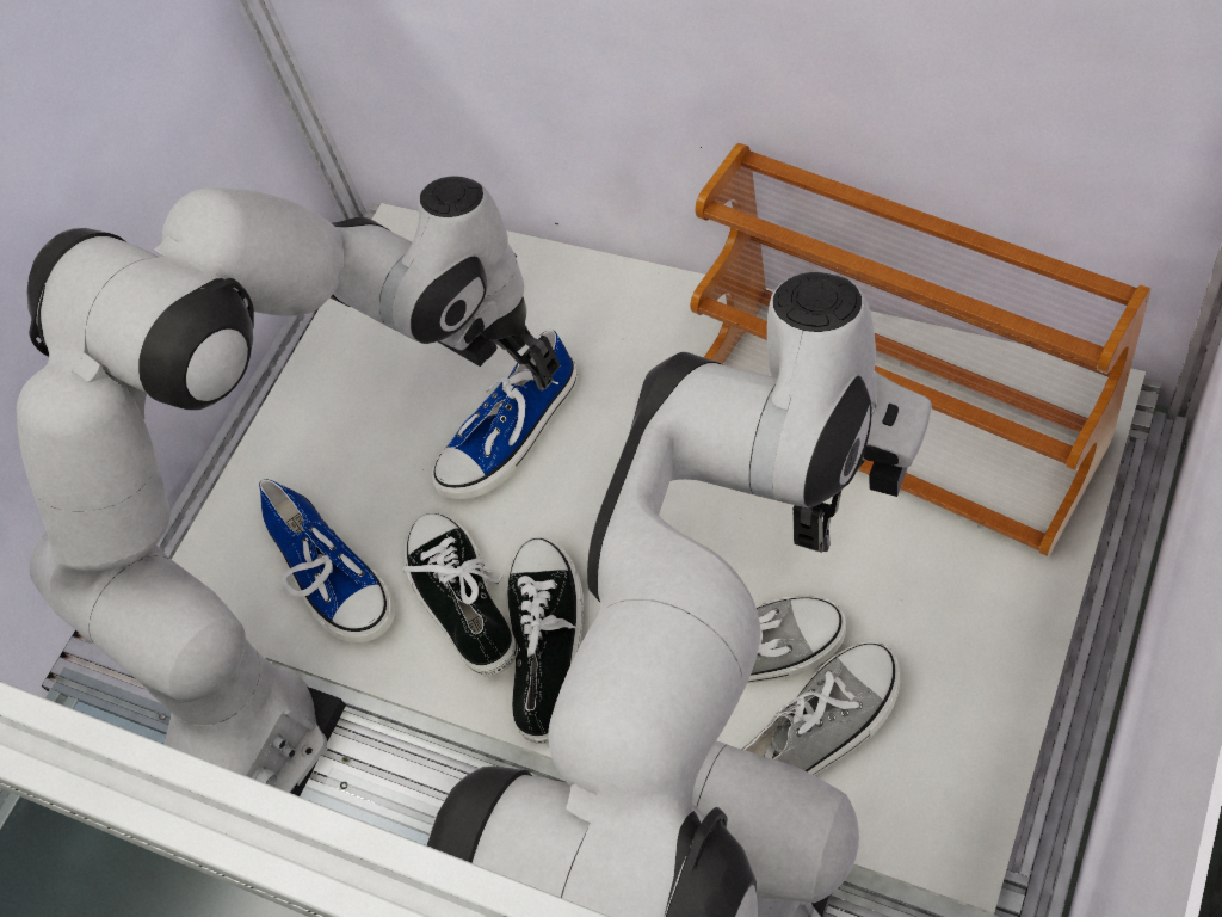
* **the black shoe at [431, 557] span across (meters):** 0.09
